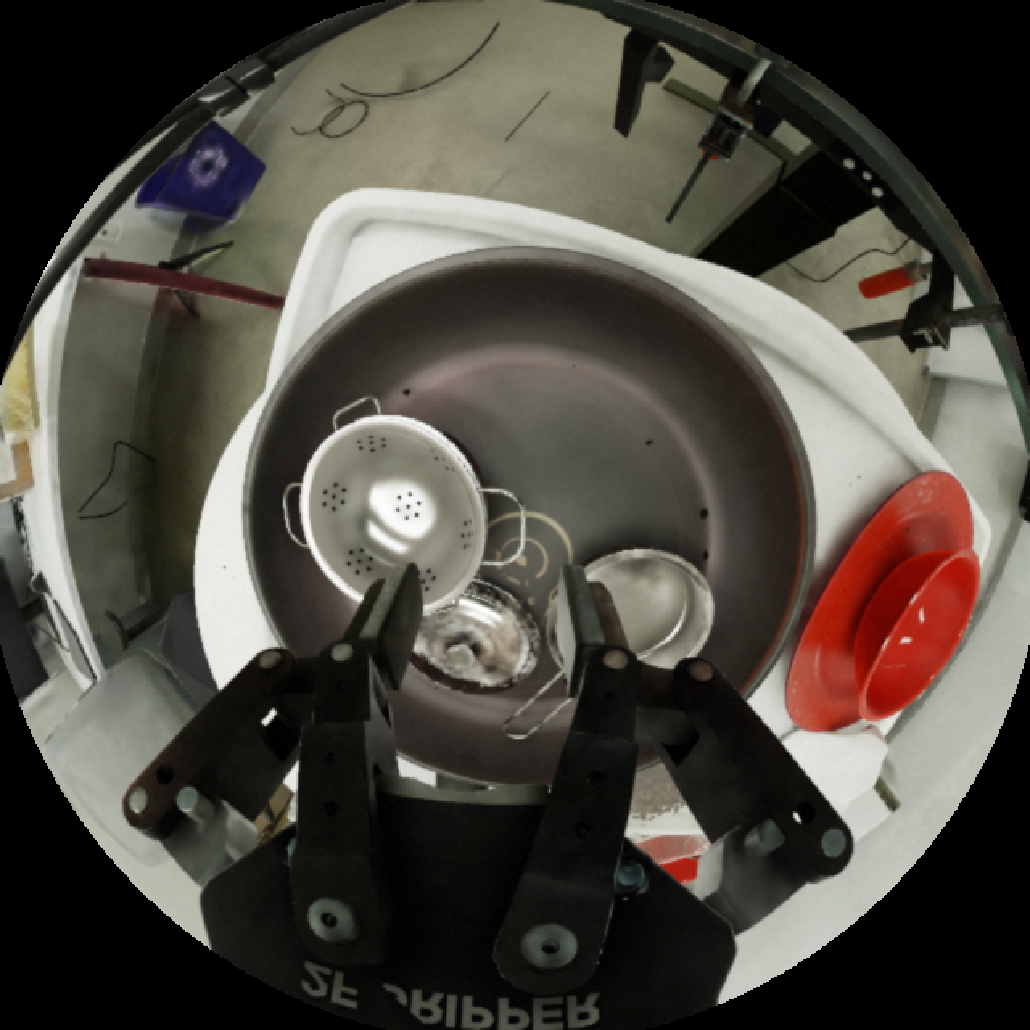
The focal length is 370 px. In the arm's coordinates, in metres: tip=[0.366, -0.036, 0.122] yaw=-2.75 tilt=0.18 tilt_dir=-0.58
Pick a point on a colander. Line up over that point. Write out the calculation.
Colander: pixel (393, 501)
Spot straight below the gripper: (514, 510)
Offset right in the picture ≈ -0.068 m
Offset up in the picture ≈ 0.006 m
Picture right, in the arm's axes = (cos(yaw), sin(yaw)) = (cos(-2.75), sin(-2.75)) = (-0.924, -0.382)
Picture up, in the arm's axes = (-sin(yaw), cos(yaw)) = (0.382, -0.924)
Move = offset right × picture right + offset up × picture up = -0.068 × (-0.924, -0.382) + 0.006 × (0.382, -0.924) = (0.065, 0.020) m
Target = tip + move = (0.366, -0.036) + (0.065, 0.020) = (0.431, -0.016) m
Length of the move = √(0.065² + 0.020²) = 0.068 m
Lined up to begin with (within 0.02 m)? 0.068 ≥ 0.02, so no
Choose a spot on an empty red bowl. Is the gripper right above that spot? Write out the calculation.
Empty red bowl: pixel (918, 609)
Spot straight below the gripper: (514, 510)
Offset right in the picture ≈ 0.380 m
Offset up in the picture ≈ -0.079 m
Picture right, in the arm's axes = (cos(yaw), sin(yaw)) = (cos(-2.75), sin(-2.75)) = (-0.924, -0.382)
Picture up, in the arm's axes = (-sin(yaw), cos(yaw)) = (0.382, -0.924)
Move = offset right × picture right + offset up × picture up = 0.380 × (-0.924, -0.382) + (-0.079) × (0.382, -0.924) = (-0.381, -0.072) m
Target = tip + move = (0.366, -0.036) + (-0.381, -0.072) = (-0.015, -0.108) m
Length of the move = √((-0.381)² + (-0.072)²) = 0.388 m
Lined up (within 0.02 m)? 0.388 ≥ 0.02, so no
